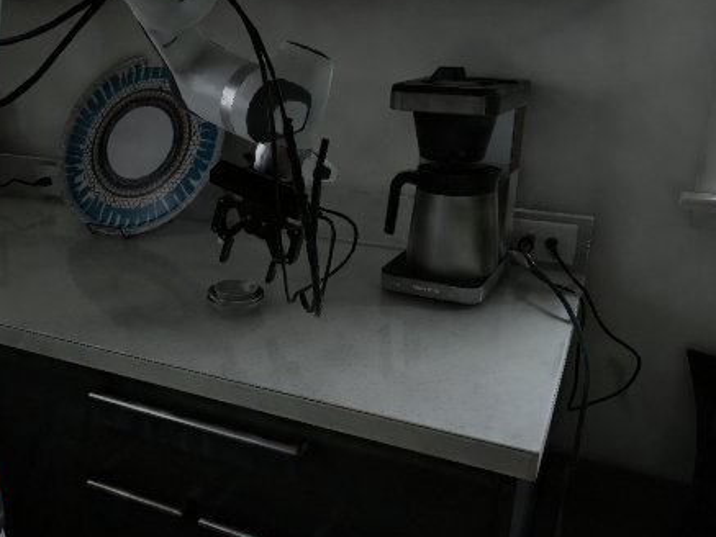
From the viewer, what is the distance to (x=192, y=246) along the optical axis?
1.39 m

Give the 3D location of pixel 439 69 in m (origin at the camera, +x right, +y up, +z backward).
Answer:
(0.132, 0.325, -1.138)

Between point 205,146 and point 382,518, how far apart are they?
34.35 inches

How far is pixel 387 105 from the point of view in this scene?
53.57 inches

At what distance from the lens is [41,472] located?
1094 millimetres

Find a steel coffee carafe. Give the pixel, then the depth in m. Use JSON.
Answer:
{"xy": [459, 252], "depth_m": 1.114}

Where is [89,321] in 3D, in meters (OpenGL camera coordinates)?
(-0.407, -0.081, -1.012)

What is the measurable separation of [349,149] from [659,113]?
56.4 cm

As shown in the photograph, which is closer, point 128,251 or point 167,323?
point 167,323

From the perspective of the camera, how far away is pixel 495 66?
1.27 meters

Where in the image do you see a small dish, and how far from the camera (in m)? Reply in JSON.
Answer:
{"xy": [228, 293], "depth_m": 1.092}

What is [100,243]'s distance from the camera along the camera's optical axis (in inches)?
54.65

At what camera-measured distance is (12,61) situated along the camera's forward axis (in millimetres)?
1662

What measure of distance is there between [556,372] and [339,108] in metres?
0.72

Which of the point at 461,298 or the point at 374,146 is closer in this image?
the point at 461,298

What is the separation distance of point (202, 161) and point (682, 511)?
1.13 metres

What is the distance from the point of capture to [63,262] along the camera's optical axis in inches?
49.74

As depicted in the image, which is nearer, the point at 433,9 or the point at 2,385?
the point at 2,385

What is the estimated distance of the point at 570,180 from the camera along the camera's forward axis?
128.3 centimetres
